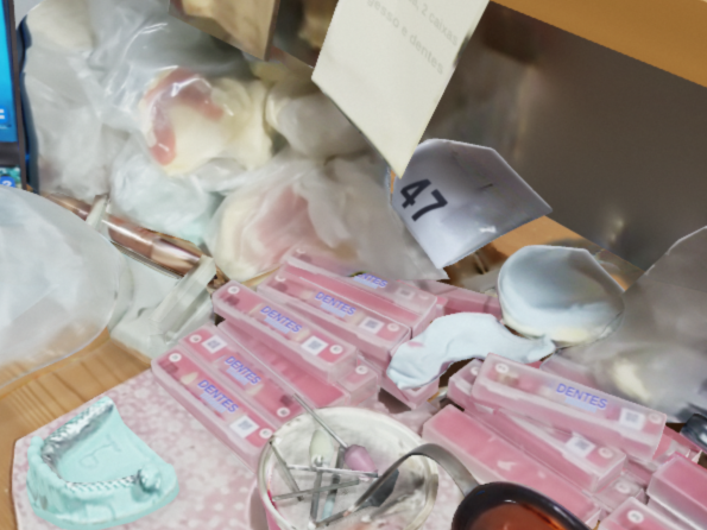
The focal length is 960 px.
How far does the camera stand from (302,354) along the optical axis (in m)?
0.514

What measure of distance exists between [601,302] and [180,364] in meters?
0.226

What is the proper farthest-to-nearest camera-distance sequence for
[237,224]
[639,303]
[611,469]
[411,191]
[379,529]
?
1. [237,224]
2. [411,191]
3. [639,303]
4. [611,469]
5. [379,529]

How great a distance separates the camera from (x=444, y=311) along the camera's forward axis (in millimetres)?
566

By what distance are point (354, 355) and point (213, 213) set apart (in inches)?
6.26

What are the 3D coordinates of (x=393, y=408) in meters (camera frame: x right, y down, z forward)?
(0.021, 0.077, 0.517)

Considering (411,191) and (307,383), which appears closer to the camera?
(307,383)

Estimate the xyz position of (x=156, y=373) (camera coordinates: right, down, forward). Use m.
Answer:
(-0.108, 0.060, 0.522)

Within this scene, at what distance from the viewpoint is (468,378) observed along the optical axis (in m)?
0.498

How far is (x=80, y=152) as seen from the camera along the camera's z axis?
25.04 inches

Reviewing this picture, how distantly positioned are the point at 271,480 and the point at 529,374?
0.459 ft

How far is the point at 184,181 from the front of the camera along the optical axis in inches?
24.18

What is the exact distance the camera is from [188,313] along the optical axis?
0.563 m

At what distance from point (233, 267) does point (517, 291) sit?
175 millimetres

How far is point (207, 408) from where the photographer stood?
0.495 meters

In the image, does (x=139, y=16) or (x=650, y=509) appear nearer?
(x=650, y=509)

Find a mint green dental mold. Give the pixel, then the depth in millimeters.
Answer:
(98, 475), 466 millimeters

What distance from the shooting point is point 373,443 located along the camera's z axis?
17.91 inches
